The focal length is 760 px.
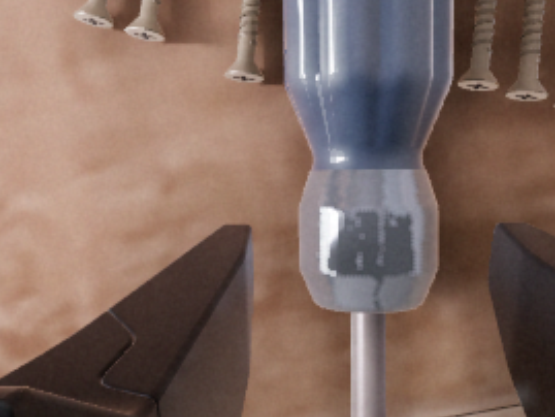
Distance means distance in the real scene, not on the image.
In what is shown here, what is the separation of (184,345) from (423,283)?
5.9cm

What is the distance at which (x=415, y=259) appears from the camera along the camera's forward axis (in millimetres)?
115

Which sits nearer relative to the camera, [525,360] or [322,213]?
[525,360]

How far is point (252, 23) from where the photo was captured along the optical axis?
0.435ft

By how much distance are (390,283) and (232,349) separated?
3.5 cm

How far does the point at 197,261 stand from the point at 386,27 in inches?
1.82

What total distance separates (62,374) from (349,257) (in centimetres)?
5.9

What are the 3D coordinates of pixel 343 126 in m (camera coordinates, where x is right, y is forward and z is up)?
(0.010, 0.115, 0.012)

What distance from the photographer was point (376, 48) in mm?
111

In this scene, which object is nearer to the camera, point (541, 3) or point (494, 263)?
point (494, 263)

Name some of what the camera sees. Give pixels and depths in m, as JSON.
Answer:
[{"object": "blue handled screwdriver", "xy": [399, 60], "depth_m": 0.110}]

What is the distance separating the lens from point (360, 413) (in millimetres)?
123

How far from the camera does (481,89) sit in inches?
5.34

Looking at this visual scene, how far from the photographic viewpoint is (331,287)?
0.117 meters

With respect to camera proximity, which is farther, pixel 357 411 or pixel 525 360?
pixel 357 411

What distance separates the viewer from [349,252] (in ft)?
0.374

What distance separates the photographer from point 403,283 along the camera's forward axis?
0.377 feet

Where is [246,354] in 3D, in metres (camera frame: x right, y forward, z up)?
(-0.004, 0.098, -0.019)
